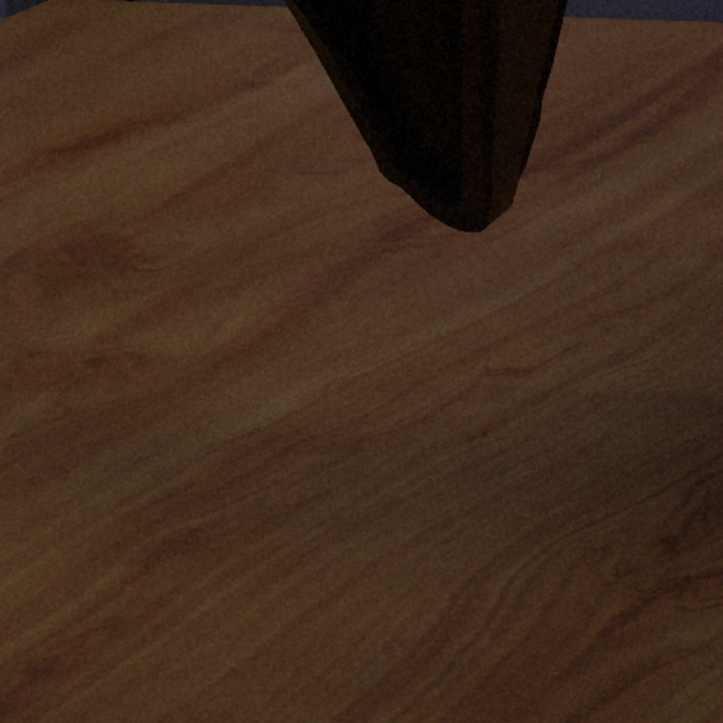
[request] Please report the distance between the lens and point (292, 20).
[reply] 127.6 cm, roughly.
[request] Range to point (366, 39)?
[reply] The depth is 47.6 cm.
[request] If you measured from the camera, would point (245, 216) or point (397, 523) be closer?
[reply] Point (397, 523) is closest.
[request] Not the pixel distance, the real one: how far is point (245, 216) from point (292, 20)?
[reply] Around 20.8 cm.
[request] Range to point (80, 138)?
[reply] Depth: 115.9 cm.
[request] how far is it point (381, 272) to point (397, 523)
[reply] Estimated: 17.2 cm.
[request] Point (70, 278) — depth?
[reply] Around 103.2 cm.
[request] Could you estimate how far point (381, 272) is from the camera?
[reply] Maybe 102.3 cm.
